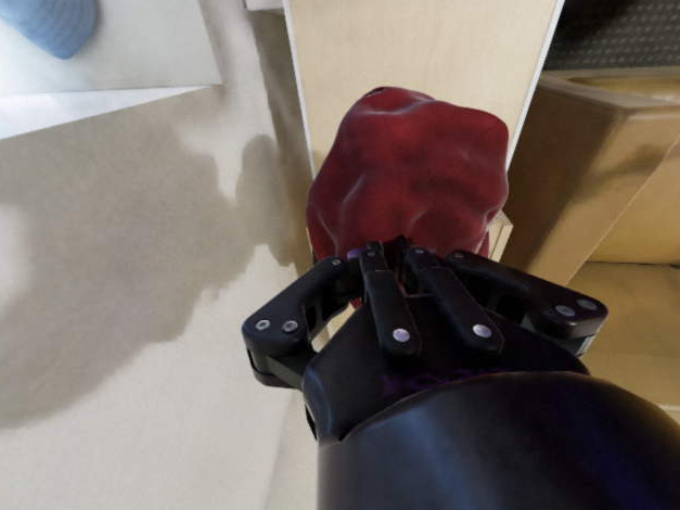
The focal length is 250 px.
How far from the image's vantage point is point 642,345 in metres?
0.66

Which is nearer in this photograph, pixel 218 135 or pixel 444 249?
pixel 444 249

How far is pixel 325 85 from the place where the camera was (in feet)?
1.27

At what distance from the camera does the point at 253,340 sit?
8.2 centimetres

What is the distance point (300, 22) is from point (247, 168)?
224mm

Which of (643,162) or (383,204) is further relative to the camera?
(643,162)

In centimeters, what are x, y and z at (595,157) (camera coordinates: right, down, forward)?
(41.9, -16.0, 40.7)

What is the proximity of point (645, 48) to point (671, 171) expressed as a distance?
1.754ft

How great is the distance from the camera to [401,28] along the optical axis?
33.6 cm

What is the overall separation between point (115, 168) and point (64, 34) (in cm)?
24.2

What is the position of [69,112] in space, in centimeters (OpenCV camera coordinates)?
(-23.5, -12.4, 21.7)

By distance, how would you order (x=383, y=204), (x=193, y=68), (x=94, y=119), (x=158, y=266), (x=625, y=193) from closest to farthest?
(x=383, y=204), (x=94, y=119), (x=158, y=266), (x=193, y=68), (x=625, y=193)

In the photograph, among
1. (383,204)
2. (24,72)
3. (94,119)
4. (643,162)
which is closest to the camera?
(383,204)

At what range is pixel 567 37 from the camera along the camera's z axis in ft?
2.65

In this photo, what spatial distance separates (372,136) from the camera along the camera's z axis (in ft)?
0.52

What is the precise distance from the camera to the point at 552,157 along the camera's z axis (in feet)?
1.64

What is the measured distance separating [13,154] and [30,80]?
37.1 cm

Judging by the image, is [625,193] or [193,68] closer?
[193,68]

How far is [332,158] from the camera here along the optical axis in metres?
0.19

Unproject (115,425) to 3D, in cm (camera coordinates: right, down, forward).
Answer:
(-20.3, 15.4, 22.7)

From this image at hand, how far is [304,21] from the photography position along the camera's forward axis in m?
0.34

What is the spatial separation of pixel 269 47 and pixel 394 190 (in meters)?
0.56

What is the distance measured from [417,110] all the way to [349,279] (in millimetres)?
128
